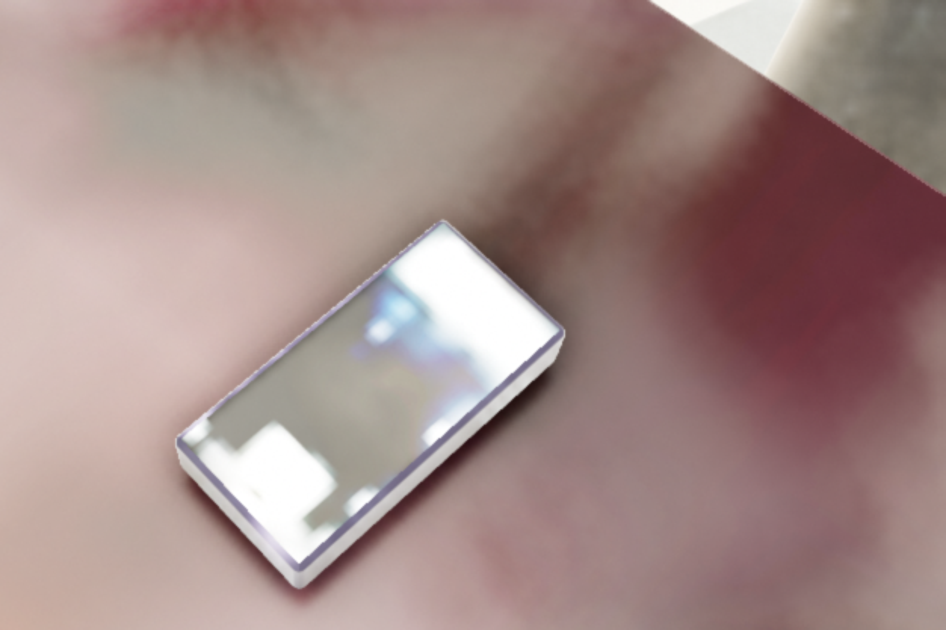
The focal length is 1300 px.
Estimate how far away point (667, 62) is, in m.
0.440
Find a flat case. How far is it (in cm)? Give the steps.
Position in the image: (473, 336)
Opposite edges: (231, 520), (504, 273)
Apparent size = √((504 − 231)² + (520 − 273)²) = 368 px
Actual size ≈ 10.7 cm
Depth = focal length × actual size ÷ apparent size = 1300 × 10.7 ÷ 368 = 37.8 cm
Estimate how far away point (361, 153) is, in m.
0.421
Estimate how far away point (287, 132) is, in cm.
42.3
